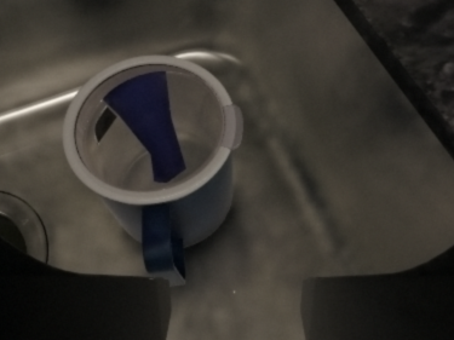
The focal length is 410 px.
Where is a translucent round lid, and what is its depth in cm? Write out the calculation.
Pixel: (145, 117)
Endpoints: (90, 188), (207, 71)
Apparent size = √((207 − 90)² + (188 − 71)²) = 165 px
Actual size ≈ 9.0 cm
Depth = focal length × actual size / apparent size = 410 × 9.0 / 165 = 22.4 cm
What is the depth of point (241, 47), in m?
0.35
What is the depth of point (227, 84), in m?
0.35
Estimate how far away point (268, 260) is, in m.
0.29
